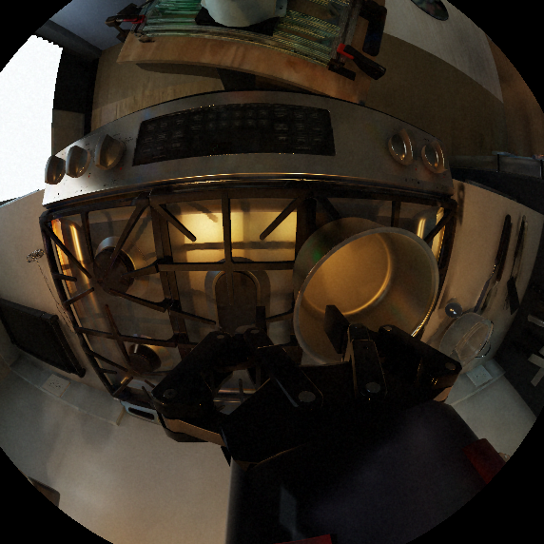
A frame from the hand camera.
**what's the real distance the black tray @ (37, 333) to the dark-handled utensil @ (506, 249)
I need it in mm. Digits only.**
1362

**What distance is the dark-handled utensil @ (506, 249) from the camera at in mm? Digits only.**
349

**Tell me which of the black tray @ (37, 333) and the range knob @ (76, 168) sits nearer to the lens.**
range knob

**Give the 3D distance separating the point at (284, 279) and the point at (345, 397). I need it in mm. Digits only.**
320

**The point at (284, 279) farther than the point at (264, 357) by in mm? Digits only.**
299

**How far into the scene is the point at (375, 206), counting from the camera in mm? Digits only.**
336

**Straight-line distance, the range knob @ (76, 168) to the point at (264, 357) in mm? Digits only.**
388

**Now determine: the point at (345, 397) or the point at (317, 81), which is farther from the camera?**
point at (317, 81)

